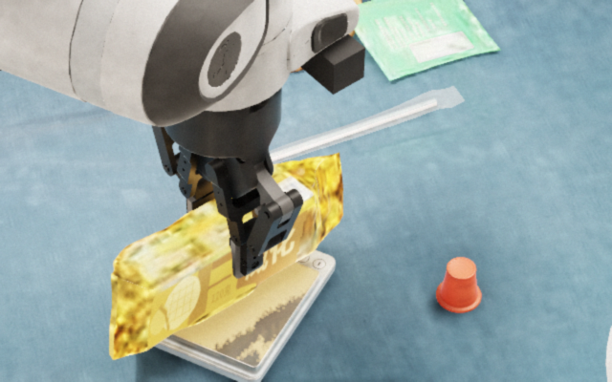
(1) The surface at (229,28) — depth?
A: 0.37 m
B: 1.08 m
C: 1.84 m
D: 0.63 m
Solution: B: 1.08 m
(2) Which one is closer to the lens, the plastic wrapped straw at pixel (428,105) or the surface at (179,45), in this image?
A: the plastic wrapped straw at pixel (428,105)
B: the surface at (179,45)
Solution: B: the surface at (179,45)
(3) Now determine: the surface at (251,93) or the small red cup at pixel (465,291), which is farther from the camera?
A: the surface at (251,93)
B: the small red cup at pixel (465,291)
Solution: B: the small red cup at pixel (465,291)
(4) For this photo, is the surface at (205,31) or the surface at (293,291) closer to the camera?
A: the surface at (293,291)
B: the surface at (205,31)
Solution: B: the surface at (205,31)
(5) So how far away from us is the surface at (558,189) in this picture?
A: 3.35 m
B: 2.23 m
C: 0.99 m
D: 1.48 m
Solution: D: 1.48 m
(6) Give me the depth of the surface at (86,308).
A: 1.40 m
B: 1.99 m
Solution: A: 1.40 m
